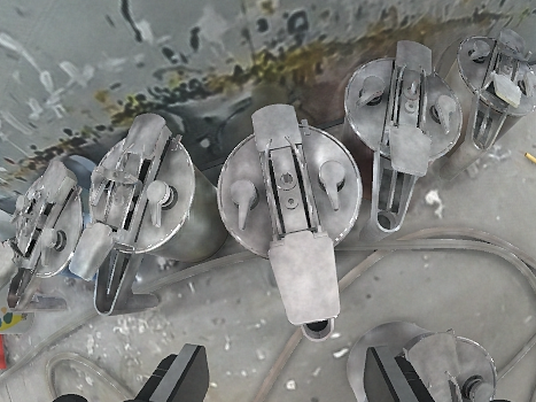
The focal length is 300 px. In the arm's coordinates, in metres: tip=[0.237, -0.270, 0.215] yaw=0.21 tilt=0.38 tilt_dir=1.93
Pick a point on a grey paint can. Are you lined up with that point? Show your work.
Grey paint can: at (412, 100)
Where the gripper would land: (302, 311)
Error right in the image ≈ 0.099 m
Error up in the image ≈ 0.177 m
Image right, in the arm's axes = (cos(yaw), sin(yaw)) = (cos(0.21), sin(0.21)) = (0.978, 0.208)
Image up, in the arm's axes = (-sin(yaw), cos(yaw)) = (-0.208, 0.978)
Move = error right × image right + error up × image up = 0.099 × (0.978, 0.208) + 0.177 × (-0.208, 0.978) = (0.060, 0.194) m
Goal = tip + move = (0.237, -0.270) + (0.060, 0.194) = (0.297, -0.076) m
Distance to move = √(0.060² + 0.194²) = 0.203 m
Lined up (within 0.02 m)? 0.203 ≥ 0.02, so no
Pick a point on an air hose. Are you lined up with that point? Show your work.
Air hose: at (412, 240)
Where the gripper would land: (302, 311)
Error right in the image ≈ 0.129 m
Error up in the image ≈ 0.077 m
Image right, in the arm's axes = (cos(yaw), sin(yaw)) = (cos(0.21), sin(0.21)) = (0.978, 0.208)
Image up, in the arm's axes = (-sin(yaw), cos(yaw)) = (-0.208, 0.978)
Move = error right × image right + error up × image up = 0.129 × (0.978, 0.208) + 0.077 × (-0.208, 0.978) = (0.110, 0.102) m
Goal = tip + move = (0.237, -0.270) + (0.110, 0.102) = (0.347, -0.168) m
Distance to move = √(0.110² + 0.102²) = 0.150 m
Lined up (within 0.02 m)? 0.150 ≥ 0.02, so no
